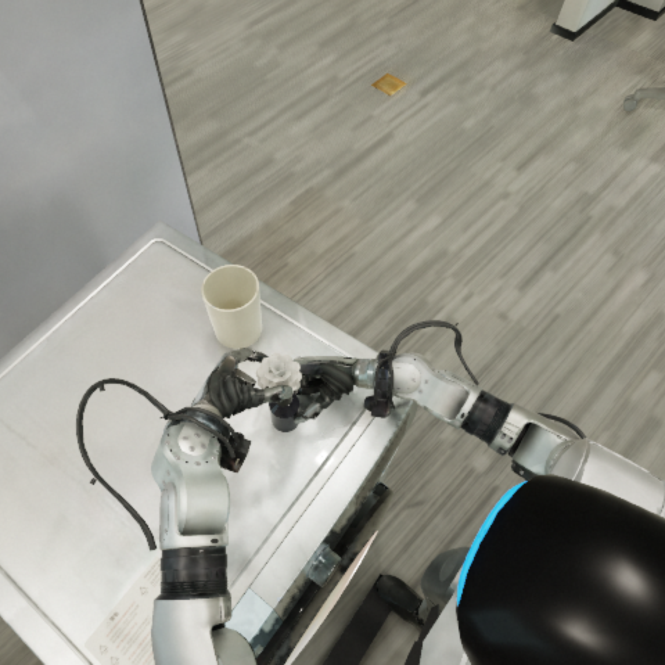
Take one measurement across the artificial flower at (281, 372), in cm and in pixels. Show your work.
Actual size ≈ 5.4 cm
Edges: (257, 369), (301, 375)
Size in the image = √((301 - 257)² + (375 - 369)²) = 44 px
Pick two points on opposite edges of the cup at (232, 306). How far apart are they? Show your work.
Actual size ≈ 7.7 cm
Edges: (209, 314), (260, 297)
Size in the image = √((260 - 209)² + (314 - 297)²) = 54 px
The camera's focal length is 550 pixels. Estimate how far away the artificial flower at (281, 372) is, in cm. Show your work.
Distance from the camera = focal length × actual size / size in the image = 550 × 5.4 / 44 = 67.5 cm
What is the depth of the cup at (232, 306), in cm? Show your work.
Distance from the camera = focal length × actual size / size in the image = 550 × 7.7 / 54 = 78.4 cm
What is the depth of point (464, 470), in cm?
158.0
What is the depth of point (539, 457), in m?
0.612
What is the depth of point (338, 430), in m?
0.782
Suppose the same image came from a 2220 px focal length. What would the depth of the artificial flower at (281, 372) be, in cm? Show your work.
Distance from the camera = focal length × actual size / size in the image = 2220 × 5.4 / 44 = 272.5 cm
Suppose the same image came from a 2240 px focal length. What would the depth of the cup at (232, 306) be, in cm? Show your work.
Distance from the camera = focal length × actual size / size in the image = 2240 × 7.7 / 54 = 319.4 cm
